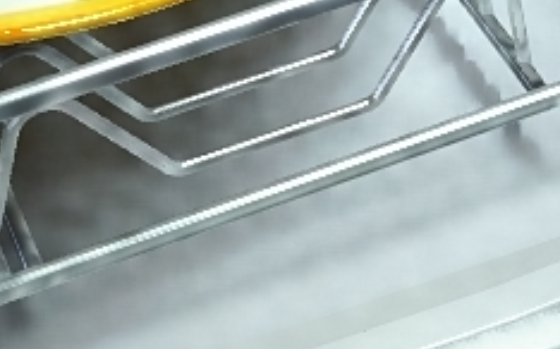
How long would a straight line from the surface at (x=336, y=201) to the surface at (x=460, y=130) be? Round it.
=> 4 cm
Tell me the distance from the viewpoint to the surface at (x=460, y=130). Round it.
=> 54 cm
How far does the surface at (x=336, y=201) lie from the point of view of this shot? Round it.
=> 56 cm
The surface at (x=503, y=144) is how far from the camera? Round it.
=> 57 cm
How far is the surface at (x=374, y=264) from me, looking through this camera? Round it.
=> 55 cm
How far back from the lens is the surface at (x=252, y=103)? Round it.
=> 60 cm
What distance is the surface at (x=391, y=290) from the camera at? Round it.
=> 54 cm
Need depth of the surface at (x=276, y=307) from the camera. Round it.
=> 54 cm
